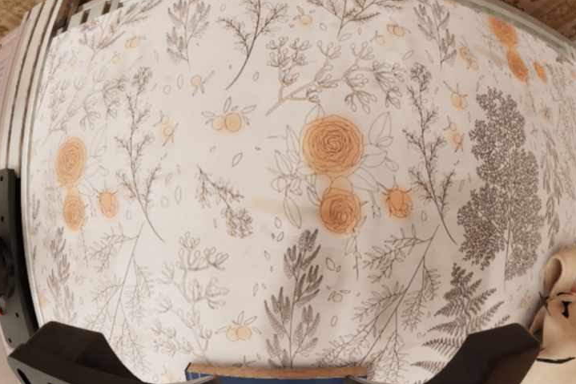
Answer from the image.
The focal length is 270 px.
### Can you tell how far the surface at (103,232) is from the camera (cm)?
17.6

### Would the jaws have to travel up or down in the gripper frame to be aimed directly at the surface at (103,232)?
up

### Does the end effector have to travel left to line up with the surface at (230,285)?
Yep.

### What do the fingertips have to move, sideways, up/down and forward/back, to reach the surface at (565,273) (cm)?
right 24.3 / up 5.0 / forward 1.5

